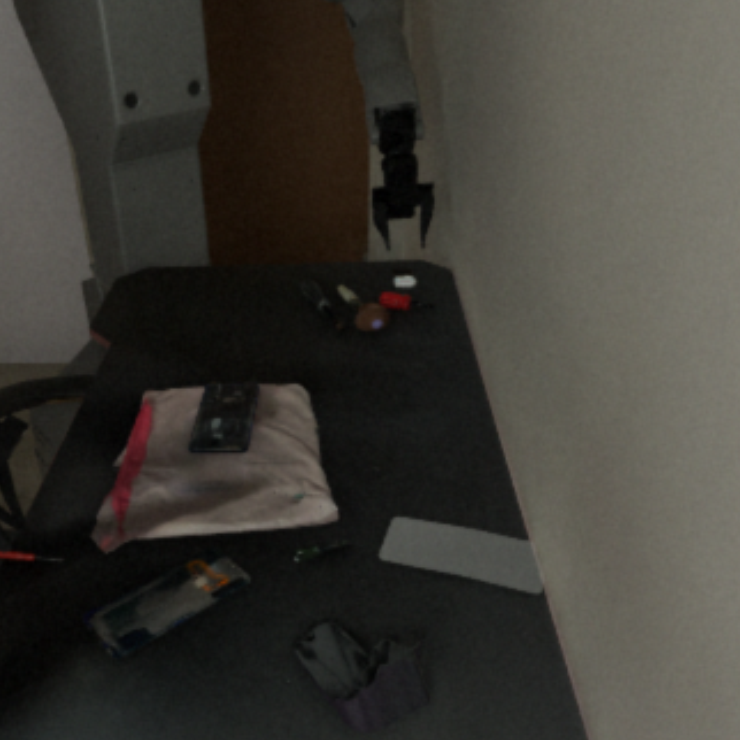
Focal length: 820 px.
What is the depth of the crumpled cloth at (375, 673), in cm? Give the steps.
True span ≈ 9.2 cm
Edge pixels: (313, 682), (420, 668)
Span in the image = √((420 - 313)² + (682 - 668)²) = 108 px
Depth = focal length × true span / span in the image = 820 × 9.2 / 108 = 69.9 cm
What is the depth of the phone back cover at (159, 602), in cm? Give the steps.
True span ≈ 15.6 cm
Edge pixels: (98, 639), (231, 560)
Span in the image = √((231 - 98)² + (639 - 560)²) = 155 px
Depth = focal length × true span / span in the image = 820 × 15.6 / 155 = 82.5 cm
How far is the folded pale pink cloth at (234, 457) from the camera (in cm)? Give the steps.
True span ≈ 24.2 cm
Edge pixels: (120, 472), (319, 447)
Span in the image = √((319 - 120)² + (472 - 447)²) = 201 px
Depth = focal length × true span / span in the image = 820 × 24.2 / 201 = 98.7 cm
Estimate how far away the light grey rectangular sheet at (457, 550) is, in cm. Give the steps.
True span ≈ 15.8 cm
Edge pixels: (386, 535), (542, 569)
Span in the image = √((542 - 386)² + (569 - 535)²) = 160 px
Depth = focal length × true span / span in the image = 820 × 15.8 / 160 = 81.0 cm
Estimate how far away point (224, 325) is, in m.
1.318
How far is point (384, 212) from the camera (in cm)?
137.2
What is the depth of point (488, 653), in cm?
73.2
